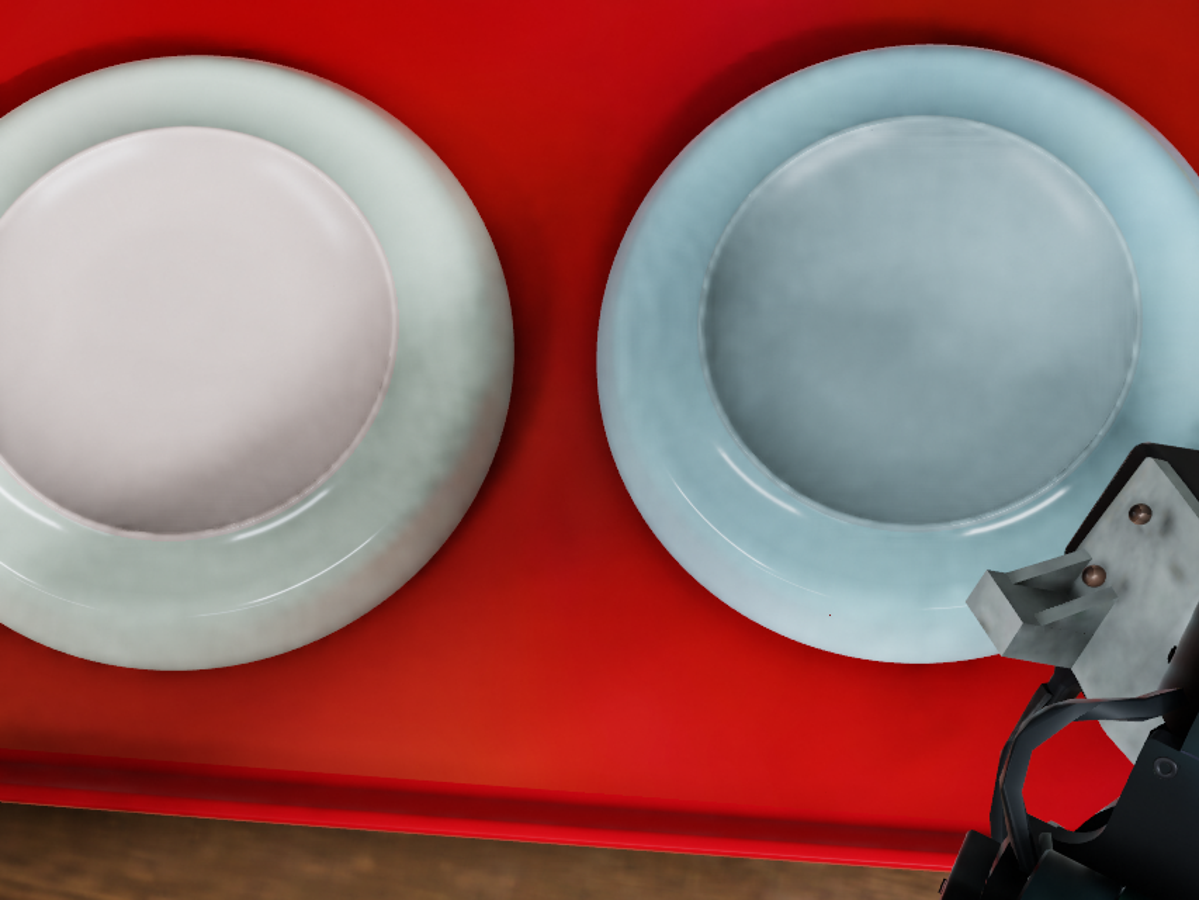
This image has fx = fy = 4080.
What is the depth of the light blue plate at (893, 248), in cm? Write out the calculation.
True size ≈ 18.0 cm
Opposite edges: (662, 544), (1165, 137)
Size in pixels = sqrt((1165 - 662)^2 + (544 - 137)^2) = 647 px
Distance = focal length * true size / size in pixels = 4080 * 18.0 / 647 = 113.5 cm
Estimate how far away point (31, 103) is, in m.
1.160
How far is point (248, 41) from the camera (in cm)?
118.7
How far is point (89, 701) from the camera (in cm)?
112.4
